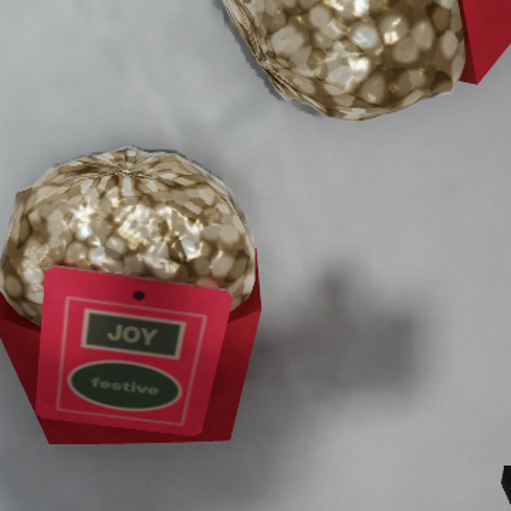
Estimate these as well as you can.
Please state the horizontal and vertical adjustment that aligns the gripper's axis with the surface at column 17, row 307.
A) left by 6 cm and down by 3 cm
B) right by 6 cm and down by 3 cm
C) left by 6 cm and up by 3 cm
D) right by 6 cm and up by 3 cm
A
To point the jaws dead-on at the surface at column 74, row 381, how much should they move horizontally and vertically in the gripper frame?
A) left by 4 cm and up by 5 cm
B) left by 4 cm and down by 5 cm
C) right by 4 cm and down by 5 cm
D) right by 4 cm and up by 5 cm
B
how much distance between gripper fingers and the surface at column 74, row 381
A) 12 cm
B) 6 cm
A
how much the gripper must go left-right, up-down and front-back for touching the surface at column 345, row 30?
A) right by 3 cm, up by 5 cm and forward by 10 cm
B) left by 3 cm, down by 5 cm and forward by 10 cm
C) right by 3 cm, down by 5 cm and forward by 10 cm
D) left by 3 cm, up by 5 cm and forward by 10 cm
A
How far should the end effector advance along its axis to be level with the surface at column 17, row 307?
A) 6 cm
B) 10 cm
B
